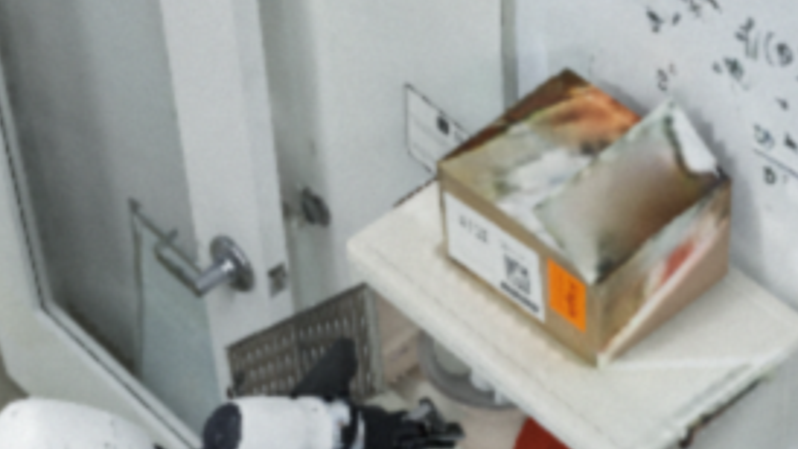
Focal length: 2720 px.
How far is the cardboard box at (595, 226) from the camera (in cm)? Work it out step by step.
Actual size ~ 30.1 cm
Edge pixels: (506, 107), (666, 321)
Size in the image = sqrt((666 - 506)**2 + (321 - 107)**2) = 267 px
Depth = focal length * actual size / size in the image = 2720 * 30.1 / 267 = 306.6 cm
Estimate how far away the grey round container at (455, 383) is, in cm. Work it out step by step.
Actual size ~ 13.9 cm
Edge pixels: (416, 348), (503, 419)
Size in the image = sqrt((503 - 416)**2 + (419 - 348)**2) = 112 px
Depth = focal length * actual size / size in the image = 2720 * 13.9 / 112 = 337.6 cm
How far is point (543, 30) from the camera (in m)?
3.188
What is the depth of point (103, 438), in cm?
285.7
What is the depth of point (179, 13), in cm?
362.8
